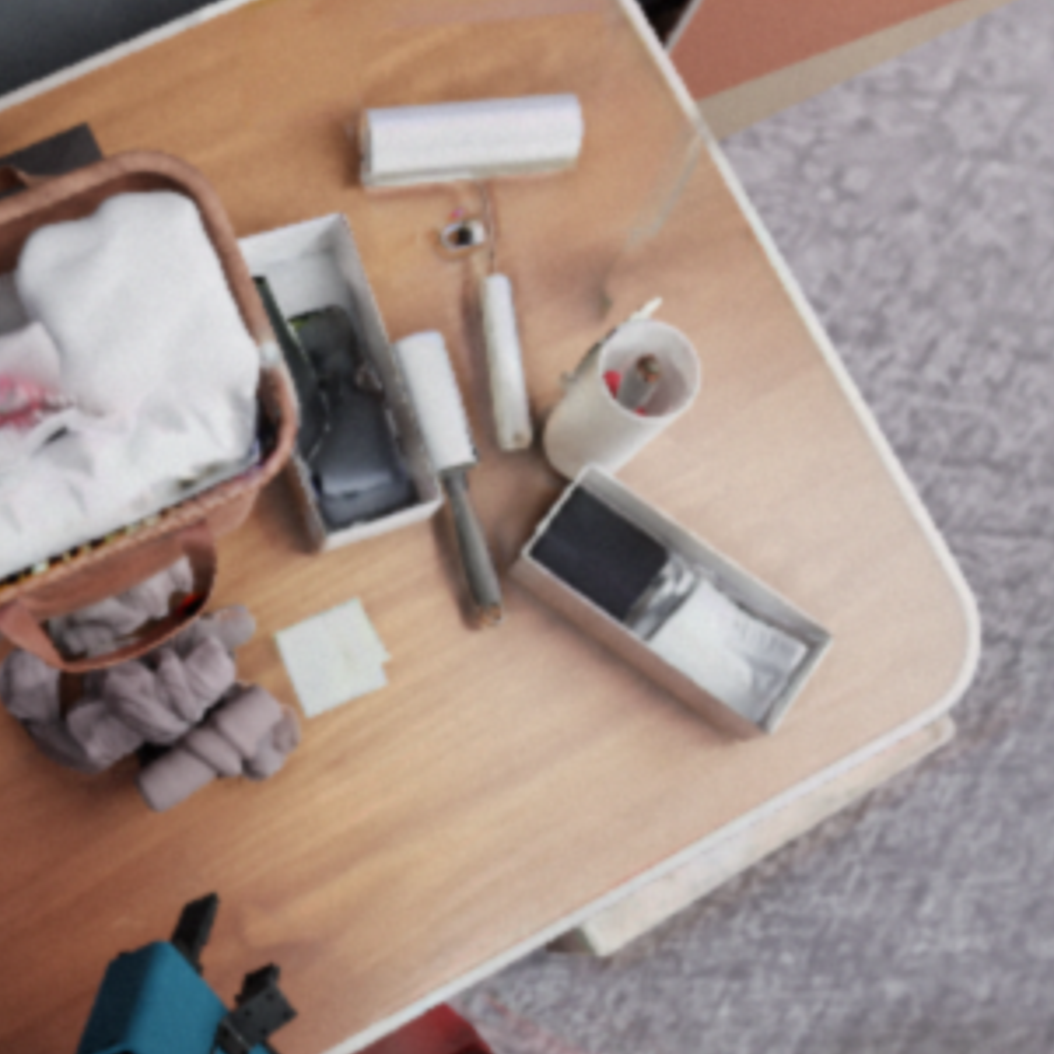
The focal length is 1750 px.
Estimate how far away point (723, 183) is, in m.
1.377
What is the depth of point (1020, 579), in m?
2.130
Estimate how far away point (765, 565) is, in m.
1.340
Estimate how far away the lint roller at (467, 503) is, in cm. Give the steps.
True size ≈ 21.8 cm
Edge pixels: (413, 333), (504, 616)
Apparent size = √((504 − 413)² + (616 − 333)²) = 297 px
Distance from the camera = focal length × true size / apparent size = 1750 × 21.8 / 297 = 128.5 cm
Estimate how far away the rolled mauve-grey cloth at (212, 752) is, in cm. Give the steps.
True size ≈ 11.1 cm
Edge pixels: (147, 801), (277, 704)
Apparent size = √((277 − 147)² + (801 − 704)²) = 162 px
Distance from the camera = focal length × true size / apparent size = 1750 × 11.1 / 162 = 119.9 cm
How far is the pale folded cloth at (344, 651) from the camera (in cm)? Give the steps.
True size ≈ 7.3 cm
Edge pixels: (290, 675), (380, 637)
Apparent size = √((380 − 290)² + (675 − 637)²) = 98 px
Distance from the camera = focal length × true size / apparent size = 1750 × 7.3 / 98 = 130.4 cm
